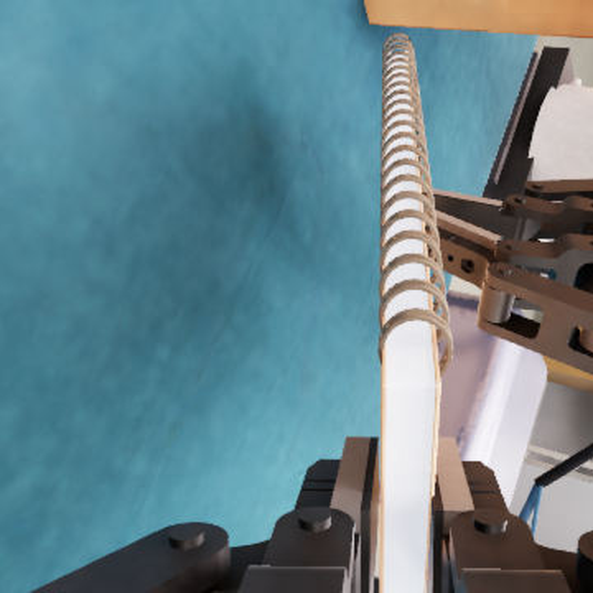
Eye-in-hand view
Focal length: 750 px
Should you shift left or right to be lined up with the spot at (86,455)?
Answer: left
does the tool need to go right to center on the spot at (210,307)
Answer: Nope
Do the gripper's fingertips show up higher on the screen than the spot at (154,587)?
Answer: Yep
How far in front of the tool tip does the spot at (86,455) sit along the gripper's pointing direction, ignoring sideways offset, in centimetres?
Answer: 12.1
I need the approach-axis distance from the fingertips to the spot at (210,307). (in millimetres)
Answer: 180
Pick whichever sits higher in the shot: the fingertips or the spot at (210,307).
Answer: The spot at (210,307)
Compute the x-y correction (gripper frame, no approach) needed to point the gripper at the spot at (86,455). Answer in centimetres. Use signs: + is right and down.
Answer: (-11.6, 4.0)
